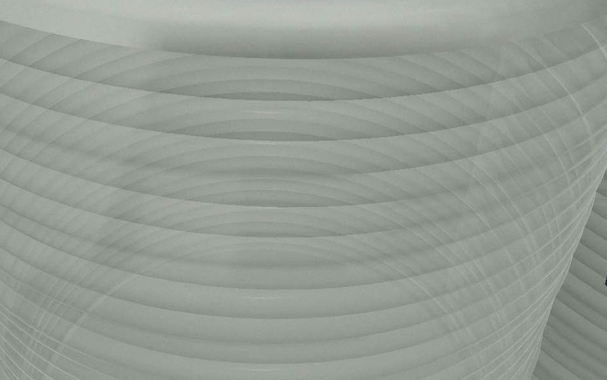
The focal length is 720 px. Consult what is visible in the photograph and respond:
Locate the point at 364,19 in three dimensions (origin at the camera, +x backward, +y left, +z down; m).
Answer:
(-0.054, -0.005, -0.013)

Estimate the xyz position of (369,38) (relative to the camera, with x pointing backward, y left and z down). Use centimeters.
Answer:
(-5.4, -0.5, -1.1)

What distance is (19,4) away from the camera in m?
0.06

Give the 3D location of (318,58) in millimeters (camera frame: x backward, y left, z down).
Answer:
(-54, -1, -10)

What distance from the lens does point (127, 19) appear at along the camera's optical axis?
54 millimetres

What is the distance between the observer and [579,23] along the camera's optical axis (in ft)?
0.20

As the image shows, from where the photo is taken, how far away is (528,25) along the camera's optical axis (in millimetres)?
58

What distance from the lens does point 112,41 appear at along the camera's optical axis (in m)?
0.06

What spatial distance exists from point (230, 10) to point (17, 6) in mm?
17

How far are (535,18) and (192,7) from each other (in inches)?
1.07

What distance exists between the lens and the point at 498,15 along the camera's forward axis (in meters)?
0.06

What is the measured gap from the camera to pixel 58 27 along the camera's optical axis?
0.181 feet

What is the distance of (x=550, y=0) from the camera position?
58 millimetres

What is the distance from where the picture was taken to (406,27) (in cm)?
5.4

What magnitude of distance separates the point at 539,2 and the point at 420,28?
11mm
